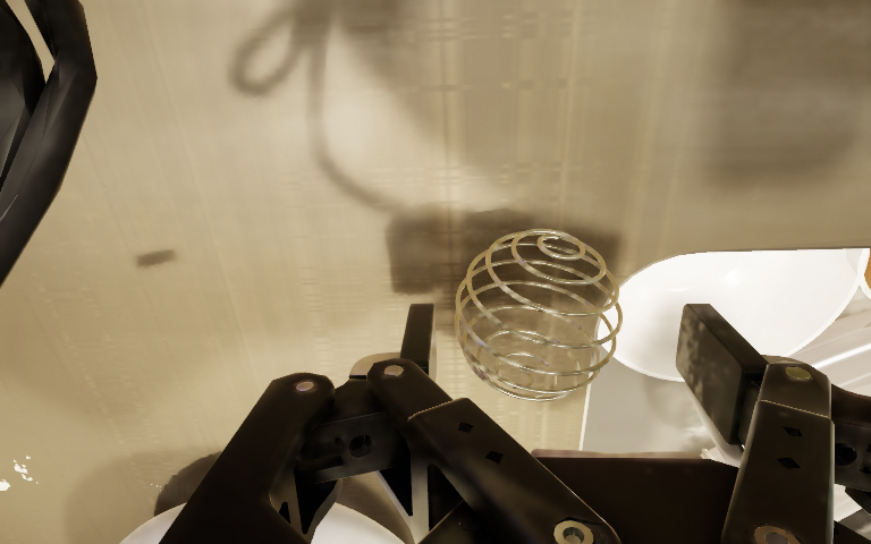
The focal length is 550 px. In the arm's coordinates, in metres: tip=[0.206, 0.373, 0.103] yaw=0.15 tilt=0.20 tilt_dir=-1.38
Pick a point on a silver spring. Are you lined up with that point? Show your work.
Silver spring: at (543, 231)
Spot straight below the gripper: (539, 269)
Gap right in the picture ~ -0.002 m
Gap up in the picture ~ 0.025 m
Picture right, in the arm's axes = (cos(yaw), sin(yaw)) = (cos(0.15), sin(0.15)) = (0.989, 0.149)
Picture up, in the arm's axes = (-sin(yaw), cos(yaw)) = (-0.149, 0.989)
Move = gap right * picture right + gap up * picture up = -0.002 * (0.989, 0.149) + 0.025 * (-0.149, 0.989) = (-0.006, 0.024) m
Target = tip + move = (0.206, 0.373) + (-0.006, 0.024) = (0.200, 0.397) m
Length of the move = sqrt((-0.006)**2 + 0.024**2) = 0.025 m
Lined up (within 0.02 m)? 0.025 >= 0.02, so no
